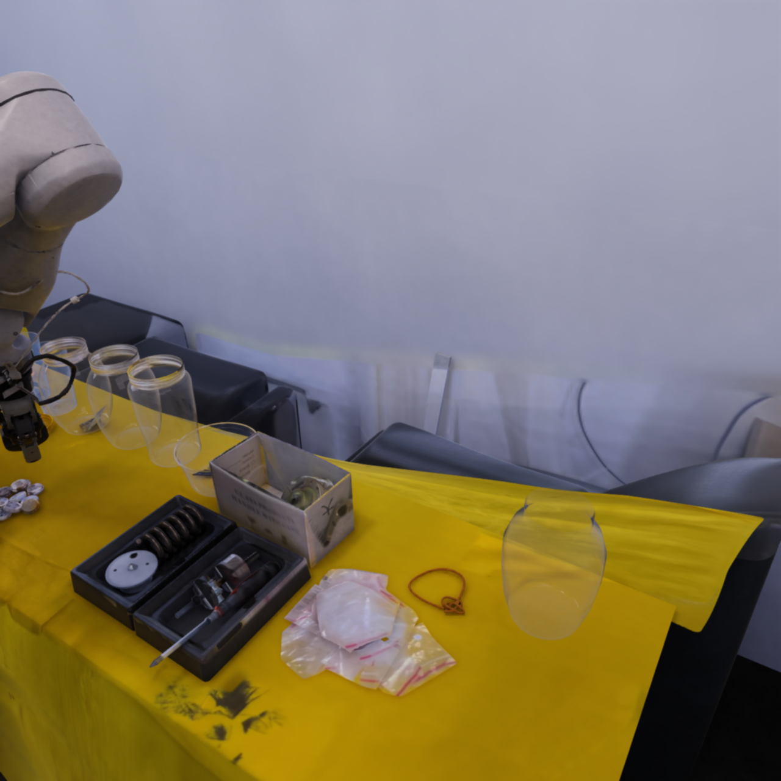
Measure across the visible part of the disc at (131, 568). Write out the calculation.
Real span ≈ 5.8 cm
Edges: (121, 590), (141, 550)
Span in pixels = √((141 - 121)² + (590 - 550)²) = 45 px
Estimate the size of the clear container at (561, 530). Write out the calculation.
Real span ≈ 18.3 cm
Edges: (553, 486), (553, 640)
Span in pixels = 640 - 486 = 154 px
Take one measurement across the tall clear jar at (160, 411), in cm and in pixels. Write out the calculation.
Real span ≈ 9.6 cm
Edges: (136, 419), (195, 401)
Span in pixels = √((195 - 136)² + (419 - 401)²) = 62 px
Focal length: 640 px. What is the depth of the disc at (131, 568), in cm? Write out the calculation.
Distance = focal length × real span / span in pixels = 640 × 5.8 / 45 = 82.5 cm
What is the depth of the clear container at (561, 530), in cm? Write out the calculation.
Distance = focal length × real span / span in pixels = 640 × 18.3 / 154 = 76.1 cm
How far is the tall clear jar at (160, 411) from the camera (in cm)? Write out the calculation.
Distance = focal length × real span / span in pixels = 640 × 9.6 / 62 = 99.1 cm
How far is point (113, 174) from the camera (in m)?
0.600
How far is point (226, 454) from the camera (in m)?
0.956
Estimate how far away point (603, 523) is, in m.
0.998
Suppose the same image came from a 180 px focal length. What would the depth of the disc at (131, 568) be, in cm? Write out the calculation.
Distance = focal length × real span / span in pixels = 180 × 5.8 / 45 = 23.2 cm
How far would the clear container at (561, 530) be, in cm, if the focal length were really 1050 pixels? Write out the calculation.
Distance = focal length × real span / span in pixels = 1050 × 18.3 / 154 = 124.8 cm
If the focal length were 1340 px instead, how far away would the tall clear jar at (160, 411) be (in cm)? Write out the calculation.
Distance = focal length × real span / span in pixels = 1340 × 9.6 / 62 = 207.5 cm
